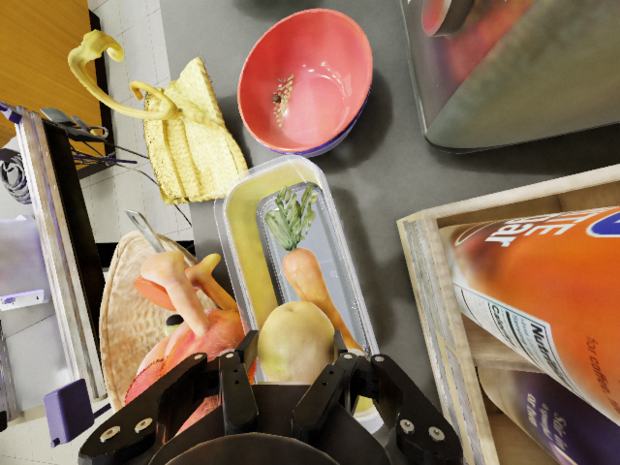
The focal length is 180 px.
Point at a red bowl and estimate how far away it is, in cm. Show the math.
Pixel: (307, 35)
Opposite edges: (253, 46), (356, 114)
Span in pixels = sqrt((356 - 253)^2 + (114 - 46)^2) = 123 px
Real span: about 13.1 cm
Depth = focal length * real span / span in pixels = 180 * 13.1 / 123 = 19.2 cm
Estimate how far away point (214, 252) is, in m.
0.262
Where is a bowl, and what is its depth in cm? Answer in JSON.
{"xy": [354, 120], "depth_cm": 17.2}
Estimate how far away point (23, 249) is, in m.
0.319
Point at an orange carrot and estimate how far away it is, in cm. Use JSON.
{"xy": [305, 263], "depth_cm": 18.6}
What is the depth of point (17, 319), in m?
0.380
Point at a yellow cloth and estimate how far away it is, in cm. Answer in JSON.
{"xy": [193, 137], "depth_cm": 25.3}
